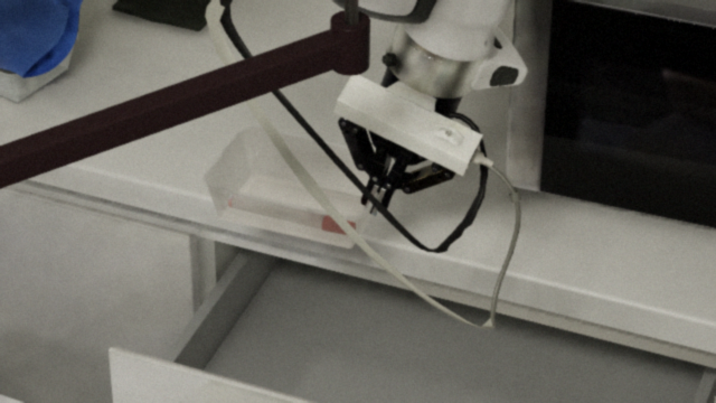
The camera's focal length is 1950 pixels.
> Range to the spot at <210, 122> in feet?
7.2
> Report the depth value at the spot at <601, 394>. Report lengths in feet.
7.0
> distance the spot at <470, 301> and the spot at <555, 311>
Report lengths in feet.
0.3
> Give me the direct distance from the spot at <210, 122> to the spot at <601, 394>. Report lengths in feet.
1.7
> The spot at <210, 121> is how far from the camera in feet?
7.2
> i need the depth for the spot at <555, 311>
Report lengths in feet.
6.6
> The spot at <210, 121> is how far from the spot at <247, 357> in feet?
0.9
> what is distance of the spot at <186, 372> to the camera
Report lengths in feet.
6.4
